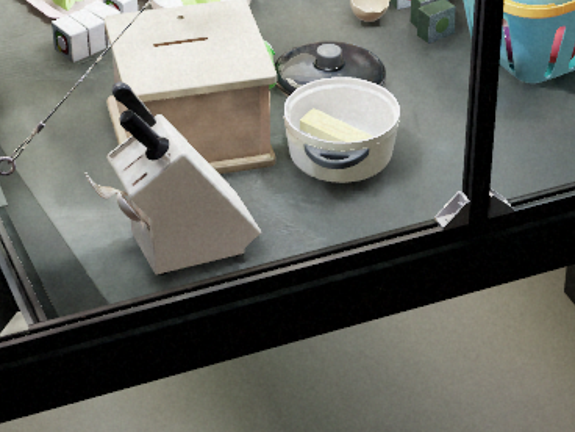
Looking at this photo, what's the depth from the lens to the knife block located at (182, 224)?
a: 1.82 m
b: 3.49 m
a
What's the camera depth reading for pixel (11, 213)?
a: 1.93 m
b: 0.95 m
a
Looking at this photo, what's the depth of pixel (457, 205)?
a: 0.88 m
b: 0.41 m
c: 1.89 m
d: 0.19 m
c
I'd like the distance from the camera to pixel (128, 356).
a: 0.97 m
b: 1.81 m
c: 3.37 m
b
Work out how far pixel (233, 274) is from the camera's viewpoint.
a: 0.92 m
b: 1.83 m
b
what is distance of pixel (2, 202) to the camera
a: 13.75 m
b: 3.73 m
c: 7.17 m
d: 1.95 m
d
